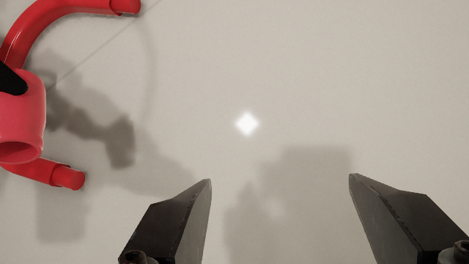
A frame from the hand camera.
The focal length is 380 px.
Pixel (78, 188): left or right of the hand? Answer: left
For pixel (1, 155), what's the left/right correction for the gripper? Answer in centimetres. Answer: 13 left
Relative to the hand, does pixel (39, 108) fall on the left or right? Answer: left
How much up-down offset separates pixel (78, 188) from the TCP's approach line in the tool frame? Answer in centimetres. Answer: 7 down
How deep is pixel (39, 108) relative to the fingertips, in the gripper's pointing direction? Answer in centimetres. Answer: 5
